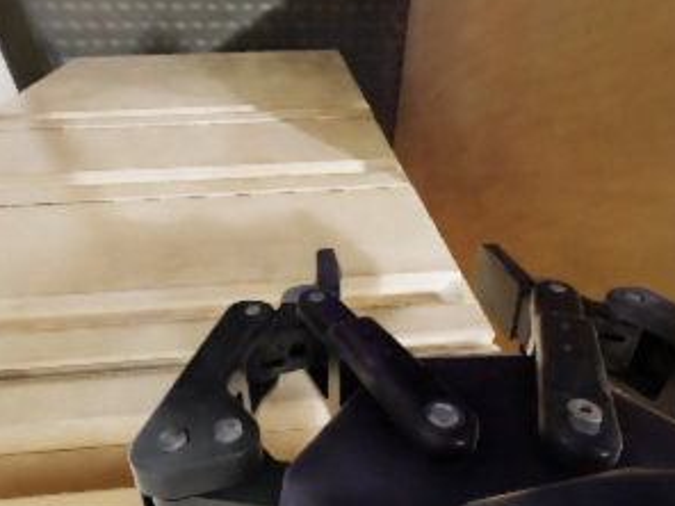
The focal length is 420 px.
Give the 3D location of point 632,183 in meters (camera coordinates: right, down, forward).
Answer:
(0.159, -0.036, 0.234)

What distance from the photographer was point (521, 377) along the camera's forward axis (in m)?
0.093

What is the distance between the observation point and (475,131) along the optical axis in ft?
1.398

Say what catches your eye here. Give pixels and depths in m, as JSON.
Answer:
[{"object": "cabinet drawer", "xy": [233, 99], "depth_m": 0.451}]

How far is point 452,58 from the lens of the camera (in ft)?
1.568

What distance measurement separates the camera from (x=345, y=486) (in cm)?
6.8

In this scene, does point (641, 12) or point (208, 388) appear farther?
point (641, 12)

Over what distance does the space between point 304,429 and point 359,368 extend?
9.0cm

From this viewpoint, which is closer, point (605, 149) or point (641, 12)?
point (641, 12)

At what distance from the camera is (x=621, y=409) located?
0.084 meters

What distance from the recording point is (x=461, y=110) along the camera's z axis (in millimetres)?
459

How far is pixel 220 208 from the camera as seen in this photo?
0.266 meters

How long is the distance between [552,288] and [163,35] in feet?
2.476

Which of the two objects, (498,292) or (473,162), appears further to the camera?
(473,162)

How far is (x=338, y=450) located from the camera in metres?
0.075

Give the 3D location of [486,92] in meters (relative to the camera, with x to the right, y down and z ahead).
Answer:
(0.137, -0.146, 0.399)

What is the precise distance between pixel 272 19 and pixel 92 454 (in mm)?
704

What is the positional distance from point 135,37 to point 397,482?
0.802 m
